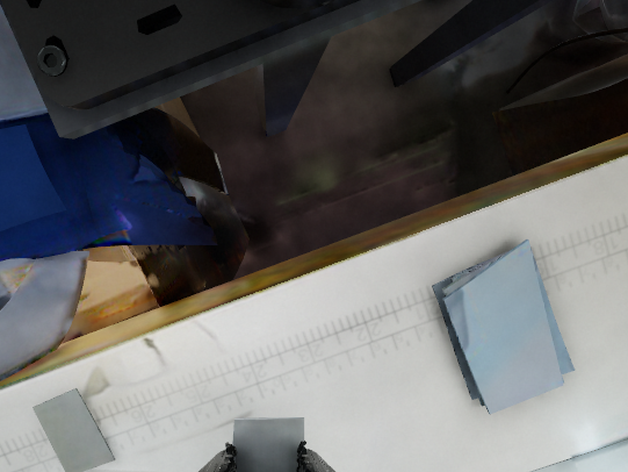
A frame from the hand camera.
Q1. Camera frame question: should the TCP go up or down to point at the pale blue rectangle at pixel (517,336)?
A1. I'd say up.

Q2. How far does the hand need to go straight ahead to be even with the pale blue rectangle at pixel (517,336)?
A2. 3.1 centimeters in the pointing direction.

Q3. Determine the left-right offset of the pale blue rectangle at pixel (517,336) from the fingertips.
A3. From here, 10.0 centimeters to the right.

